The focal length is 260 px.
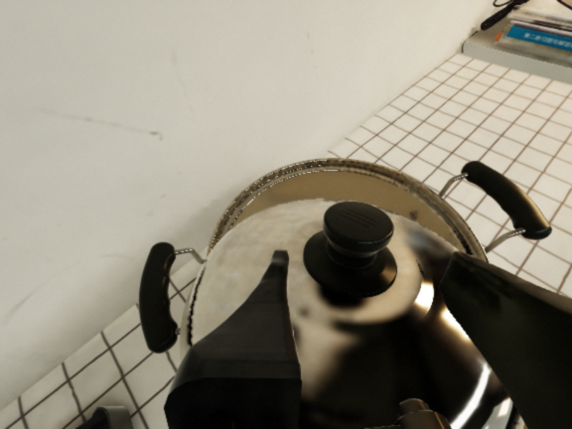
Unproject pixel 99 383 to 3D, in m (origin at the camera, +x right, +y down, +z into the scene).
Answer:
(-0.206, 0.186, 0.275)

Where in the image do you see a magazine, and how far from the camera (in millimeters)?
(550, 9), 604 millimeters

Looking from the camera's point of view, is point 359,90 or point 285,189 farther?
point 359,90

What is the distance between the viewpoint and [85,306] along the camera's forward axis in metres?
0.271

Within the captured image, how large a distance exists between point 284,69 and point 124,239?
0.252 m

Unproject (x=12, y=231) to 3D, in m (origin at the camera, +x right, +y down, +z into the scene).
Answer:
(-0.203, 0.013, 0.181)

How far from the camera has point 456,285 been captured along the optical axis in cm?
11.2

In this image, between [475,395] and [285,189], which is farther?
[285,189]

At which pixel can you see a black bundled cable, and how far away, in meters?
[493, 22], 0.657 meters

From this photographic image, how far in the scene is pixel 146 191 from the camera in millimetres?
246

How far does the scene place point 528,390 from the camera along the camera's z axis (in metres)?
0.083

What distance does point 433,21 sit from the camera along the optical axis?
49.3 centimetres

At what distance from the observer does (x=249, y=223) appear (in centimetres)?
19.9

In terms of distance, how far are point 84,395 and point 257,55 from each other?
1.314 ft

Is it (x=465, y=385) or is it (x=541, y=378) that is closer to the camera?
(x=541, y=378)

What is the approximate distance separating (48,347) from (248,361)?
35.2cm

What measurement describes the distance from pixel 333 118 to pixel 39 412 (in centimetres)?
52.5

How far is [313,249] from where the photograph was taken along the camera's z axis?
159 millimetres

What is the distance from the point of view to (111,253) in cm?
25.7
